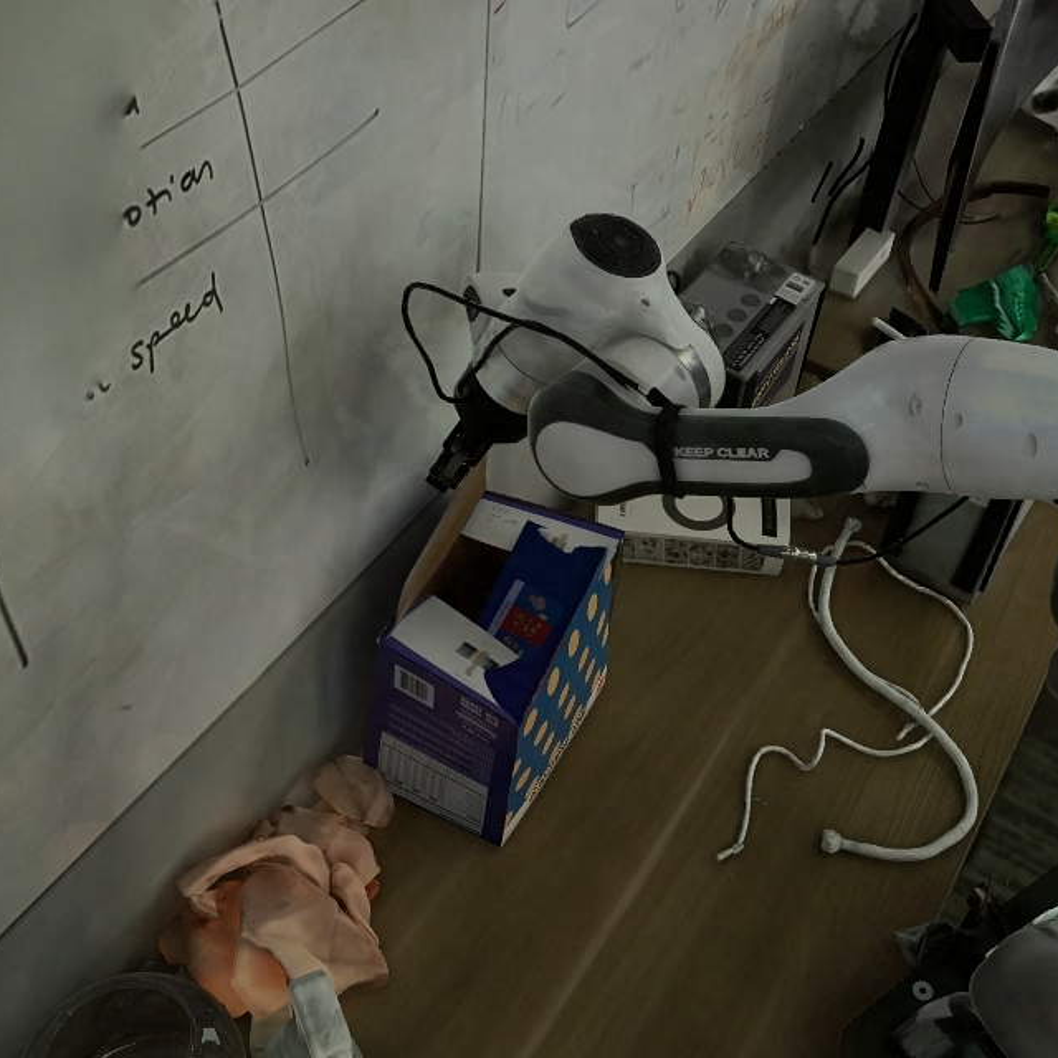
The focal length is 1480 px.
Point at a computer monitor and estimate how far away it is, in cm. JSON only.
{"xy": [1040, 42], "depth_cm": 223.3}
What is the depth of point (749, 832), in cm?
158.1
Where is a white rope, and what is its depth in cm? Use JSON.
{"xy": [845, 653], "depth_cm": 174.1}
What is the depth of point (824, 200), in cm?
239.8
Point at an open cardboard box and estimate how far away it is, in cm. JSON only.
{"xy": [445, 703], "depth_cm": 138.9}
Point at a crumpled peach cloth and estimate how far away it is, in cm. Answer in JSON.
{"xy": [295, 906], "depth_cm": 133.6}
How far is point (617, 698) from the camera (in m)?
1.670
